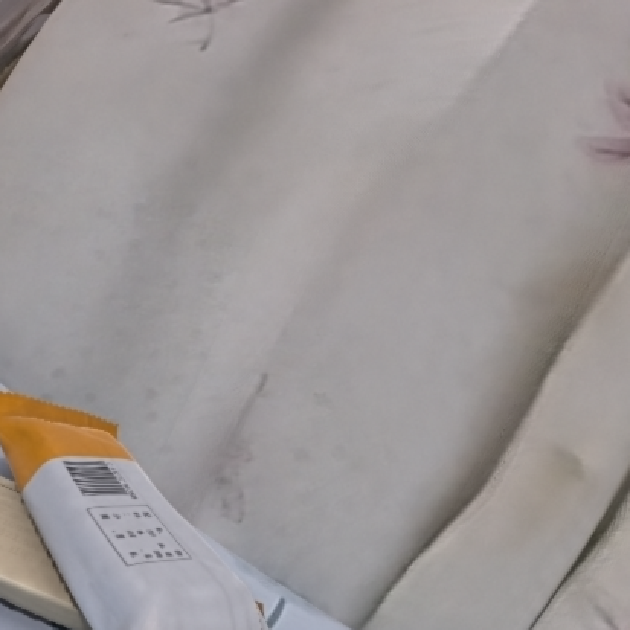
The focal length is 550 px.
1. Is the spot at pixel <115, 519> more distant from the camera than 8 centimeters?
Yes
2. For this image, determine the depth of the spot at pixel <165, 505>.
Approximately 14.6 centimeters
3. How far is it from the spot at pixel <26, 507> over to the spot at pixel <276, 620>?
Approximately 10.5 centimeters
4. Length of the straight line joining the spot at pixel <16, 487> and the spot at pixel <165, 505>?
Approximately 5.4 centimeters
5. Report the depth value at the spot at pixel <43, 566>.
Approximately 12.3 centimeters
6. What's the distance to the spot at pixel <16, 487> from the camera position?
Approximately 15.2 centimeters
7. Please tell me the depth of the spot at pixel <83, 594> as seen from the camera.
Approximately 10.9 centimeters
